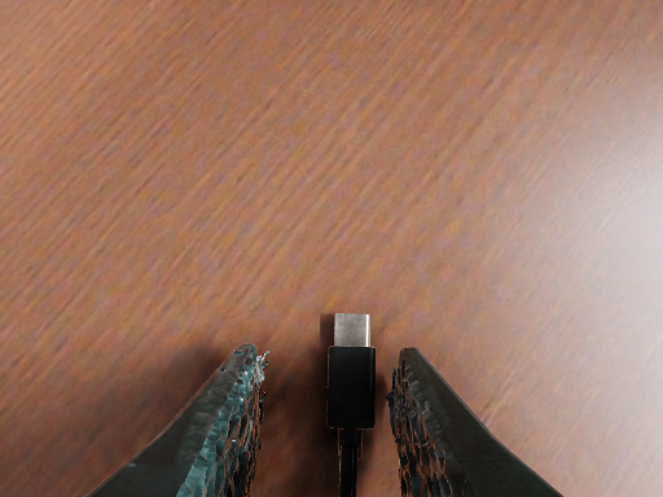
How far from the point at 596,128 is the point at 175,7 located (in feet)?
0.391

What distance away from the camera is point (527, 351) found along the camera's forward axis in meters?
0.107

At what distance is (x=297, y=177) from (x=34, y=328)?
0.239 ft

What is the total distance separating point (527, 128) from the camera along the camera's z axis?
0.387 feet

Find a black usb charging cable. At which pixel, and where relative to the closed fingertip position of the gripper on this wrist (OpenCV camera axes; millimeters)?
[350, 469], offset (5, 20, -2)

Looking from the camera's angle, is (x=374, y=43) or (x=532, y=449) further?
(x=374, y=43)

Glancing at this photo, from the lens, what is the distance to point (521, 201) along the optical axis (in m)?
0.114

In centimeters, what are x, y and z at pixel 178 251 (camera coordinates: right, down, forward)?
(-3.8, 0.1, 11.1)

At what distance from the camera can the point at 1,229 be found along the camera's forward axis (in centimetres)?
11.1

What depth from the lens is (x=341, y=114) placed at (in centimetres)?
11.8

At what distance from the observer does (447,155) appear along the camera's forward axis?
116mm

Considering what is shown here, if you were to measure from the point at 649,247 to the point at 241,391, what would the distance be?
0.104 metres

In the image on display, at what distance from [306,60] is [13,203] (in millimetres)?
84

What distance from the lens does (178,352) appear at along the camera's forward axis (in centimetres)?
10.6

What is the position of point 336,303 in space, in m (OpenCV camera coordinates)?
(0.001, 0.013, 0.108)

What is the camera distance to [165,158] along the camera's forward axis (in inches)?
4.55

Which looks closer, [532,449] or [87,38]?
[532,449]
